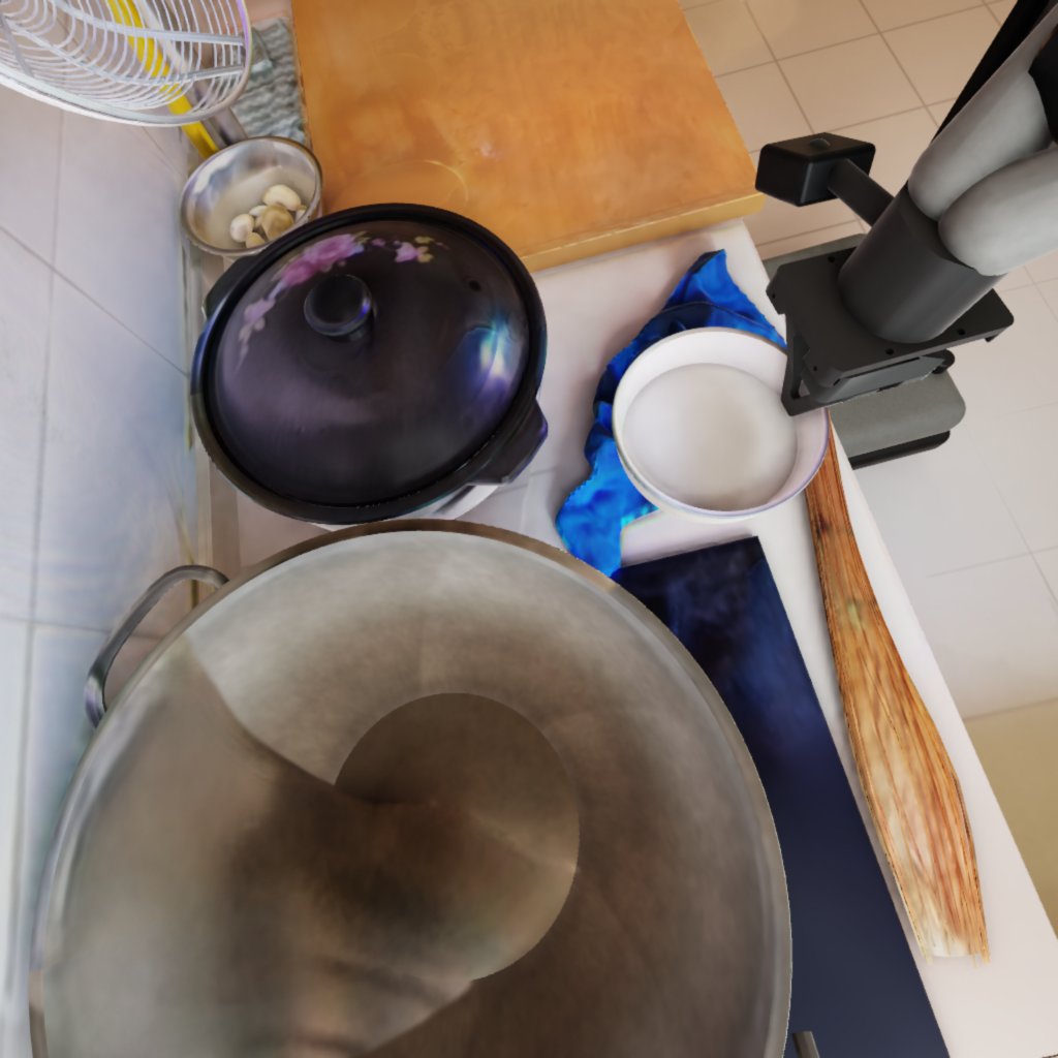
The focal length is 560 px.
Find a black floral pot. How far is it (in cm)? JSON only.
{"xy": [476, 479], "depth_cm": 39.0}
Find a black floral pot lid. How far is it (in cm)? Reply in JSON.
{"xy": [333, 398], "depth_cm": 38.5}
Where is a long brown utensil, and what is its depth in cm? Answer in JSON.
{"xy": [876, 679], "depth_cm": 39.9}
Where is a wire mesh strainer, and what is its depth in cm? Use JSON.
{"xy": [158, 120], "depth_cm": 24.5}
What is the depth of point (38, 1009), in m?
0.255
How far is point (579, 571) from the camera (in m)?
0.287
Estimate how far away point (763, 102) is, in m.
1.570
